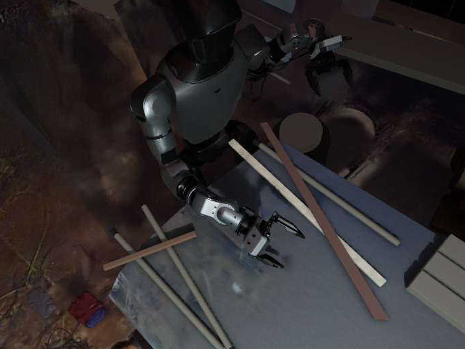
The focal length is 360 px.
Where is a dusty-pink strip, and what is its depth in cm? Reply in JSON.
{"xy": [380, 312], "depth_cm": 80.4}
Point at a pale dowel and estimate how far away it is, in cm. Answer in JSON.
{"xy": [139, 261], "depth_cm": 92.5}
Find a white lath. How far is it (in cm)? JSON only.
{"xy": [256, 165], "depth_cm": 101.8}
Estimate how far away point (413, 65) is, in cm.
110.9
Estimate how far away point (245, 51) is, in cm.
84.1
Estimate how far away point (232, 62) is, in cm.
82.6
